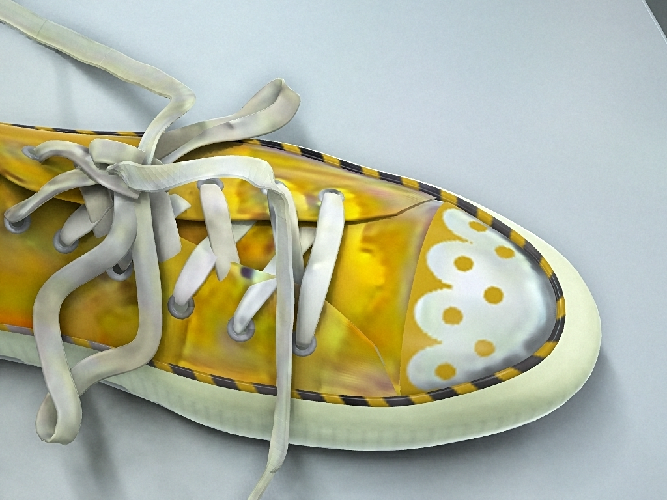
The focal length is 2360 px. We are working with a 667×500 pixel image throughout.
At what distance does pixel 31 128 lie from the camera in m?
0.691

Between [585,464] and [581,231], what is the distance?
0.075 metres

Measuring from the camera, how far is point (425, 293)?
2.142 ft

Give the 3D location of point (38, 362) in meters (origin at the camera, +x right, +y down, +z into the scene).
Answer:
(-0.086, 0.033, 0.689)

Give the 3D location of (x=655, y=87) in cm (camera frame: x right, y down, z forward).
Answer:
(10.1, -5.1, 73.8)

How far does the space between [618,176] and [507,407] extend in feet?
0.348

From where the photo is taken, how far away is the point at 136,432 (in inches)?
27.10

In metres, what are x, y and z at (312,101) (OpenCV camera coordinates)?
(-0.007, -0.046, 0.735)

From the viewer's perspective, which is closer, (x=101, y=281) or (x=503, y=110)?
(x=101, y=281)

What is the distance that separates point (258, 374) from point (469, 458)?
0.073 metres

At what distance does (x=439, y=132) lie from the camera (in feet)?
2.397

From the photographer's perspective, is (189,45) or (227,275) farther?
(189,45)

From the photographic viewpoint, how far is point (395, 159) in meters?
0.727

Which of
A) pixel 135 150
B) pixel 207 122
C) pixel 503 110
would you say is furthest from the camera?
pixel 503 110

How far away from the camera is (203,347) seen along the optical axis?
0.655m

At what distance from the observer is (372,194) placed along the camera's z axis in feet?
2.204

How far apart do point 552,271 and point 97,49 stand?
6.41 inches

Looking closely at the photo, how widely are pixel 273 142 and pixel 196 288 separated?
0.059m

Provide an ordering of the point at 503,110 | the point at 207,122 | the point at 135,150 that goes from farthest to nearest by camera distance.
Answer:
1. the point at 503,110
2. the point at 207,122
3. the point at 135,150

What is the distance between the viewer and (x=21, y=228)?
0.654 m

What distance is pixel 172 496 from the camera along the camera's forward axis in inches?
26.78

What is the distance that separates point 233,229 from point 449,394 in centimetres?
7.6
